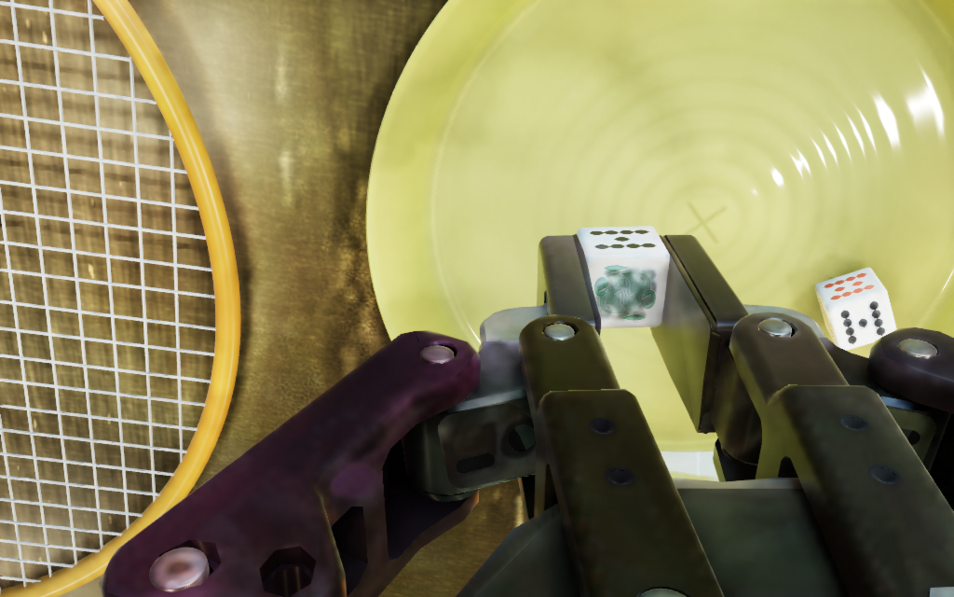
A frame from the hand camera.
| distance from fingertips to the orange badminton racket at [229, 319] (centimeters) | 12.6 |
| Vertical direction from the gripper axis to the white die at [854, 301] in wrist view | down |
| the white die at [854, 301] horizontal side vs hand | right |
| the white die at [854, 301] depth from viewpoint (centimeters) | 23.3 |
